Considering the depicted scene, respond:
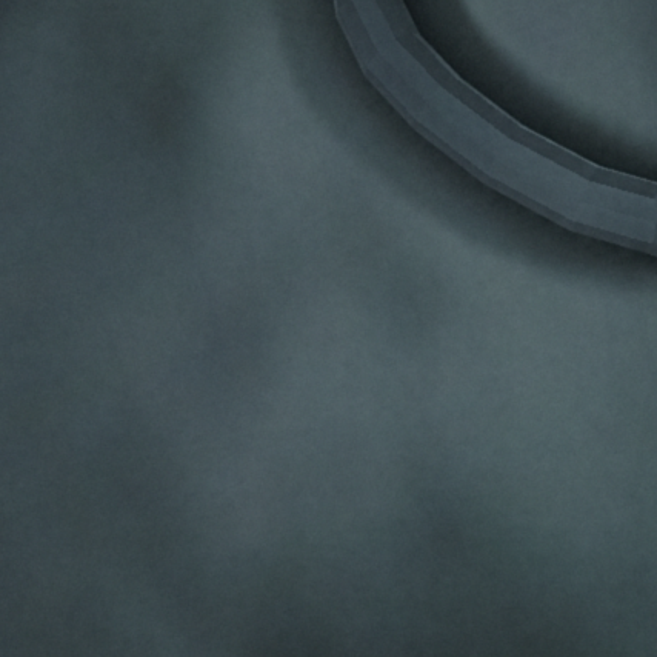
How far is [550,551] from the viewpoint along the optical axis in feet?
0.307

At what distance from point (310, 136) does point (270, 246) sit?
1.2cm

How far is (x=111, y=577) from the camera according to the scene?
9.8 cm

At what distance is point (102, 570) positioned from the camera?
0.099 metres

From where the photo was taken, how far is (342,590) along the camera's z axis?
0.314ft

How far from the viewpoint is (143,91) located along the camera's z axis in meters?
0.102

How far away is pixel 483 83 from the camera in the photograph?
0.321ft

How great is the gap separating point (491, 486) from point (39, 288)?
2.01 inches

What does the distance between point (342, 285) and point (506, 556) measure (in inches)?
1.26

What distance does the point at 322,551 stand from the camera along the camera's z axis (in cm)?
9.6

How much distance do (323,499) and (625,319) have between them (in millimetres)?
35

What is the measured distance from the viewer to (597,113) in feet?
0.316

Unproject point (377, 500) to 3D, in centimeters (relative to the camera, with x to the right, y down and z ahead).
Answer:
(0.5, 1.7, 9.6)

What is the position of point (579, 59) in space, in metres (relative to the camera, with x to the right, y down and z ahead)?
(0.026, -0.028, 0.097)

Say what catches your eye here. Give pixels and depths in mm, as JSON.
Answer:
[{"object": "grey curved cord", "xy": [476, 140], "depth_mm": 83}]
